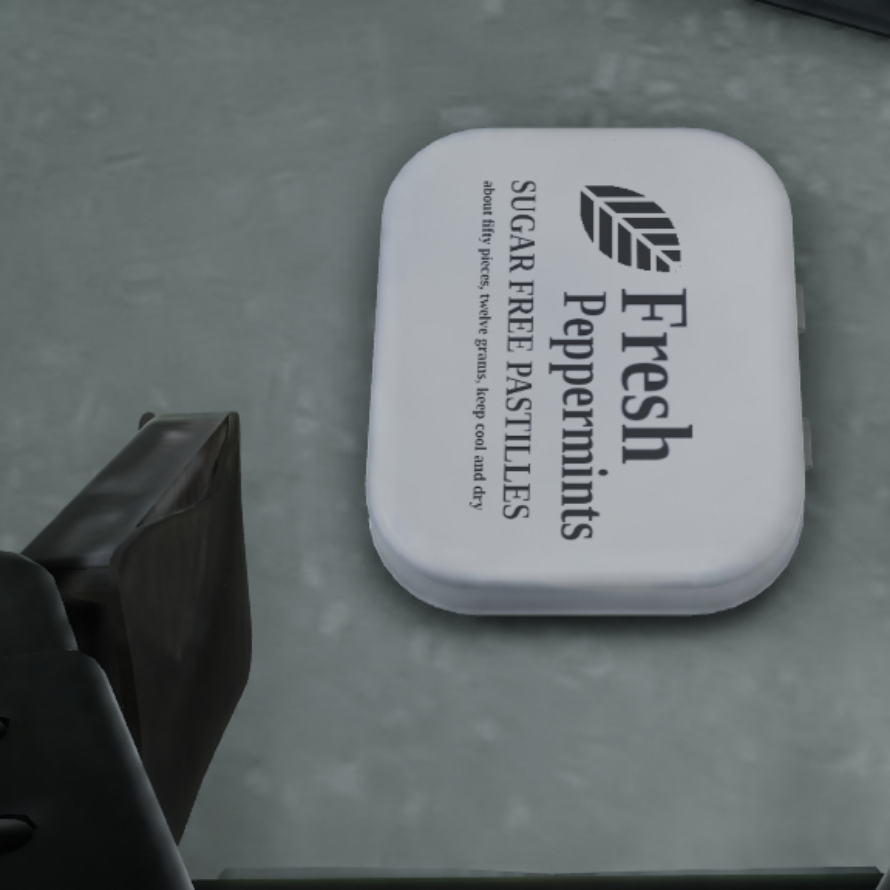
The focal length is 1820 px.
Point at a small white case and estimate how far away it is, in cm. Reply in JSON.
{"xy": [663, 305], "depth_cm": 20.9}
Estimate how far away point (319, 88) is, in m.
0.240
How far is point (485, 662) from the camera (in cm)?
20.6
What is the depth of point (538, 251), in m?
0.212
